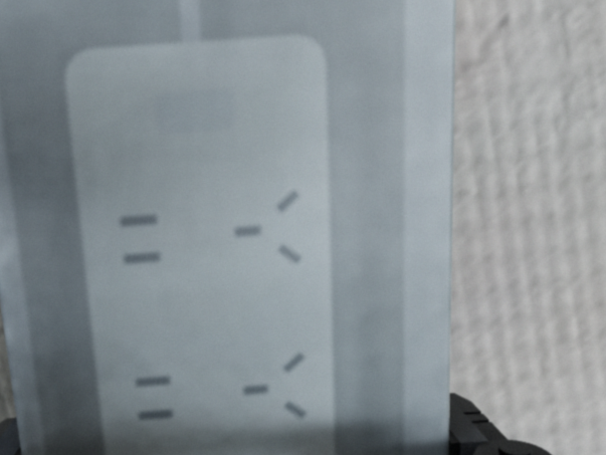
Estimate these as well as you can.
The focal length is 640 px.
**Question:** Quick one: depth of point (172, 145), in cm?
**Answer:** 9.7 centimeters

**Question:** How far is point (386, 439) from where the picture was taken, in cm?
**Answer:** 11.1 centimeters

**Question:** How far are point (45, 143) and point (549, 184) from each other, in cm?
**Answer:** 18.9 centimeters

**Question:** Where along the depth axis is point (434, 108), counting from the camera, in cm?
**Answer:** 10.2 centimeters

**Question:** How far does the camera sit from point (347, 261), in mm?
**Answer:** 104 millimeters

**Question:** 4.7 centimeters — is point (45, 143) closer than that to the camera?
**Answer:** No

